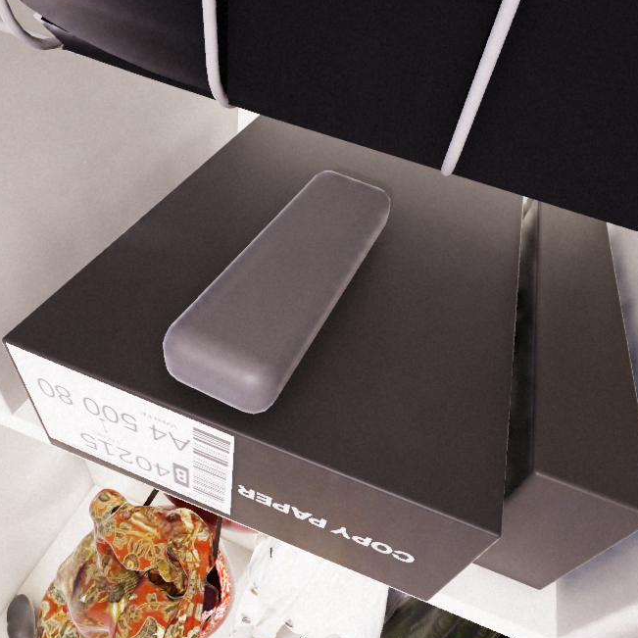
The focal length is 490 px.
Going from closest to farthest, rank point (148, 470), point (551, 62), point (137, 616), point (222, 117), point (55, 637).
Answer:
point (551, 62), point (148, 470), point (222, 117), point (137, 616), point (55, 637)

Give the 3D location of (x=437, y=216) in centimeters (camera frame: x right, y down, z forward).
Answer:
(8.3, -7.2, 33.7)

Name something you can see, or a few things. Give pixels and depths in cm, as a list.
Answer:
- grey case [295,263]: 23.2 cm

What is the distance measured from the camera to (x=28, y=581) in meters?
1.077

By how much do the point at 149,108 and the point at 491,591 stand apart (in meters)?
0.349

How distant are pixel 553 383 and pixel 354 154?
0.234 meters

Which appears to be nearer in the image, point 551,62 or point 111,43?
point 551,62

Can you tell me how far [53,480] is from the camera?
104.8cm

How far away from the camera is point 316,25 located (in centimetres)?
9.1

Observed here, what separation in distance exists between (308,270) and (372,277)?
0.063m

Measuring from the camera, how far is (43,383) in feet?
0.744

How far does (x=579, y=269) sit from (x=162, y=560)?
2.700ft

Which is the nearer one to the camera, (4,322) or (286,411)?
(286,411)

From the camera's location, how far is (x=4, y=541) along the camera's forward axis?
952 mm

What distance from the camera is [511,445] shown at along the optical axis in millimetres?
235

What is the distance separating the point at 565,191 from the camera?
9.6cm

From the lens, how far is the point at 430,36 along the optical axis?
86 millimetres

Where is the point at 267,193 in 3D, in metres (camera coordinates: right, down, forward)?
(-0.035, -0.084, 0.324)
